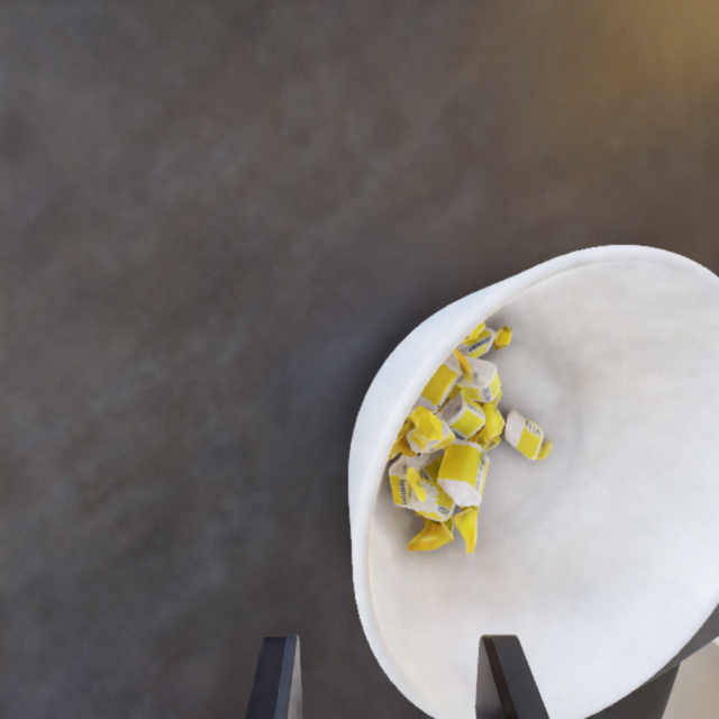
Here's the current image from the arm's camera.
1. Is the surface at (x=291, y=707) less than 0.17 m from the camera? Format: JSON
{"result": true}
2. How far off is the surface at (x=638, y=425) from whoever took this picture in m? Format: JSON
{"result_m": 0.211}
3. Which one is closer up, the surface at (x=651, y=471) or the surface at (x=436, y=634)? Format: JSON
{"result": "surface at (x=436, y=634)"}
